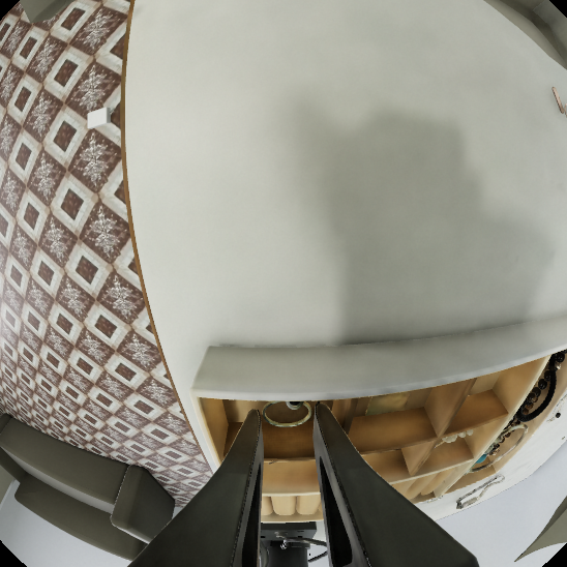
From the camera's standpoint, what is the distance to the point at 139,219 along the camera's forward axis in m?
0.073

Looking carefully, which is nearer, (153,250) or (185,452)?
(153,250)

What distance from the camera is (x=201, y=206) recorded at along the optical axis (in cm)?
7.2

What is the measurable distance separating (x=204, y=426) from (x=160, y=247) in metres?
0.062

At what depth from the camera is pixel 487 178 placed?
2.63 inches

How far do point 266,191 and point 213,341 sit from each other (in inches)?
2.19

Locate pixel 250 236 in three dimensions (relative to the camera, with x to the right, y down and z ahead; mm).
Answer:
(-10, -14, 76)

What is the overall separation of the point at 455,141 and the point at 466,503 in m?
0.414

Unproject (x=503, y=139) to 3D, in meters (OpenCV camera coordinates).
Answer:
(0.077, -0.050, 0.060)

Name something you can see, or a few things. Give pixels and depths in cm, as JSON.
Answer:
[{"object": "silver beaded bangle", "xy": [514, 427], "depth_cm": 10.9}]

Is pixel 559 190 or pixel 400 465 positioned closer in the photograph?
pixel 559 190

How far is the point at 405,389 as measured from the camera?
0.072 m

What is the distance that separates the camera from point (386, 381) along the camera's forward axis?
74 mm

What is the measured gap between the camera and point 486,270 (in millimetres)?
81

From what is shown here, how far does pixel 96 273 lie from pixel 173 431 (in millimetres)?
1025

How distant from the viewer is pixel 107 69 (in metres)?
0.556

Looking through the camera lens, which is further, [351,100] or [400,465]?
[400,465]

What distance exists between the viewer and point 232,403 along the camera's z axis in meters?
0.102
